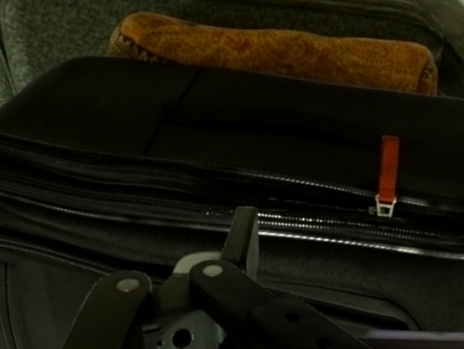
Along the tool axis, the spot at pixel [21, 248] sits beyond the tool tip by 13.4cm.
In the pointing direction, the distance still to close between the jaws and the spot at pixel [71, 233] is 13.2cm.
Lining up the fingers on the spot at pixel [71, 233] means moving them 18.4cm to the left and 7.6cm down.
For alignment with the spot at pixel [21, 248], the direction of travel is left.
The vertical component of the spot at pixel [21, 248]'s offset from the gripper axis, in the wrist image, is 8.9cm down.
